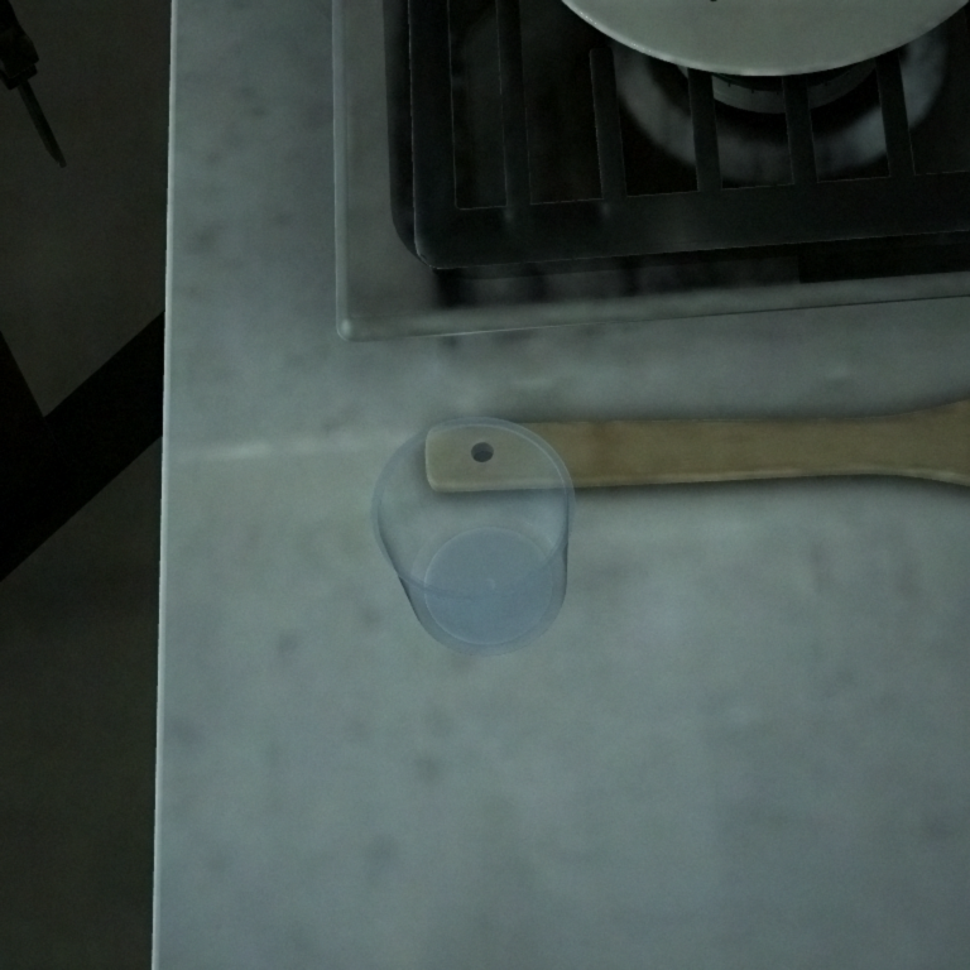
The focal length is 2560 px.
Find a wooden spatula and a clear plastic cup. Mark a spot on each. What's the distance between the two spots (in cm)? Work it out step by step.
Wooden spatula: pixel (754, 446), depth: about 92.9 cm
Clear plastic cup: pixel (436, 515), depth: about 92.3 cm
Gap across the image: about 11.8 cm
Depth gap = 92.9 - 92.3 = 0.6 cm
Total distance = sqrt(gap across the image^2 + depth gap^2) = sqrt(11.8^2 + 0.6^2) = 11.8 cm
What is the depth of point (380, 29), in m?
1.03
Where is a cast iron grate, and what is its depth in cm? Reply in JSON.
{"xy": [615, 229], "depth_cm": 93.0}
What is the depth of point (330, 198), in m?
1.00
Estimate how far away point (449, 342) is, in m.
0.97
